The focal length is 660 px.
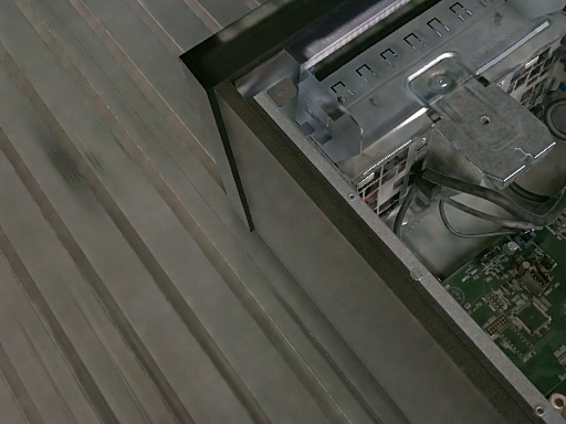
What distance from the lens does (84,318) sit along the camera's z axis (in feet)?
1.513

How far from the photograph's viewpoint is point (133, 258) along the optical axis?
0.478 meters

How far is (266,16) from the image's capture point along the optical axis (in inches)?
13.29

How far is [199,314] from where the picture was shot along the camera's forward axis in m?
0.456

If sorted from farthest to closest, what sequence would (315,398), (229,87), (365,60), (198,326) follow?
1. (198,326)
2. (315,398)
3. (365,60)
4. (229,87)

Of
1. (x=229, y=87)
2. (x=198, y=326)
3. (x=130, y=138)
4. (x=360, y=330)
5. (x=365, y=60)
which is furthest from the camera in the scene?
(x=130, y=138)

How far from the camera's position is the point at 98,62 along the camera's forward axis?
1.839 feet

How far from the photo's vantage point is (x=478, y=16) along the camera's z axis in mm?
412

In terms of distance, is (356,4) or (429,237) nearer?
(356,4)

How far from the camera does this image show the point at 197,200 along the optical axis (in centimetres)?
49.5

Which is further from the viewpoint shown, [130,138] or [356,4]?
[130,138]

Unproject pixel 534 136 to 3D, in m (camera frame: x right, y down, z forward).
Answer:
(0.143, -0.043, 0.374)

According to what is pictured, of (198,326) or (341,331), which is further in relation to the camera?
(198,326)

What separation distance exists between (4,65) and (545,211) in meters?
0.461

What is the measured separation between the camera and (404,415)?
0.416 metres

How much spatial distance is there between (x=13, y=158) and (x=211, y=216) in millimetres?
179

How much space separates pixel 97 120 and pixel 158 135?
0.178ft

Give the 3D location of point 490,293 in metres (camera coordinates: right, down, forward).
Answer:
(0.133, 0.052, 0.421)

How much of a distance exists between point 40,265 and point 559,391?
14.23 inches

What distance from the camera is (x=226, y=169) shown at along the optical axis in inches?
16.03

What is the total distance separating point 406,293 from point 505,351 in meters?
0.168

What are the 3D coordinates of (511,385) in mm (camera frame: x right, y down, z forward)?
(88, 67, 252)
